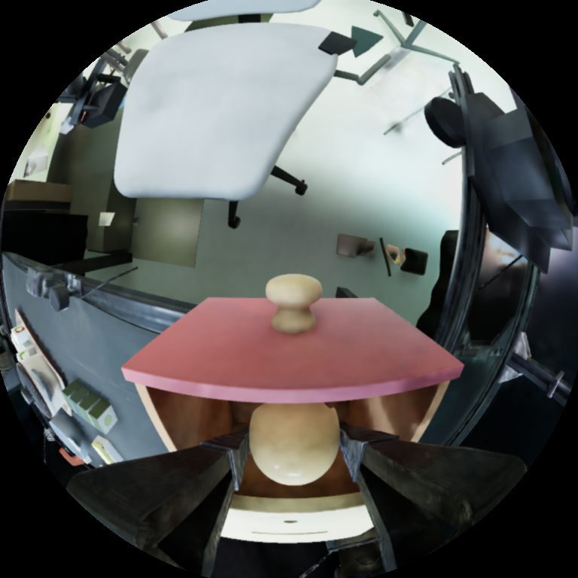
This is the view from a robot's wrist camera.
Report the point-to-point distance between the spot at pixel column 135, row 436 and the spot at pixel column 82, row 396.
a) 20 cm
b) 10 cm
b
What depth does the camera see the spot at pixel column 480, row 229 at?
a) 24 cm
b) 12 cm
b
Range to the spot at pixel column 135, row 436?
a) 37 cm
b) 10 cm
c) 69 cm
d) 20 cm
d
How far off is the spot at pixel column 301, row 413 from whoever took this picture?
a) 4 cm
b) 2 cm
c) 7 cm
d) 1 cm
c
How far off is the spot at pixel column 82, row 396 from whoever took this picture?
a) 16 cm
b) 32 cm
a
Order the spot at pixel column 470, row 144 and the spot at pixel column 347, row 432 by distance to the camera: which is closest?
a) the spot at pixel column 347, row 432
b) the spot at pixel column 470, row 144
a
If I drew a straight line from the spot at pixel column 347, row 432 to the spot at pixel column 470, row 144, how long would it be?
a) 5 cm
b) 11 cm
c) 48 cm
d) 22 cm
d
